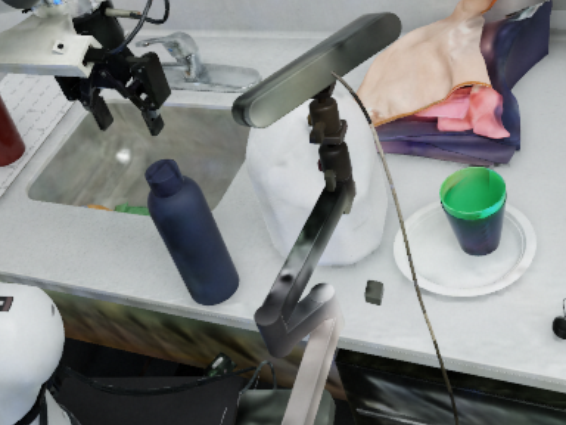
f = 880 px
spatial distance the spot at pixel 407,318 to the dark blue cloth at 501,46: 44.6 centimeters
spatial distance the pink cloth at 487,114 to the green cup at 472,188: 17.0 centimeters
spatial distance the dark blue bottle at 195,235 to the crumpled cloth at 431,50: 49.3 centimeters
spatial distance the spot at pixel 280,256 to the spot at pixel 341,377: 18.4 centimeters
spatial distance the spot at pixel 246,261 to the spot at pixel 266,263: 2.9 centimeters
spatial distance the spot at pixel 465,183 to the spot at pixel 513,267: 12.1 centimeters
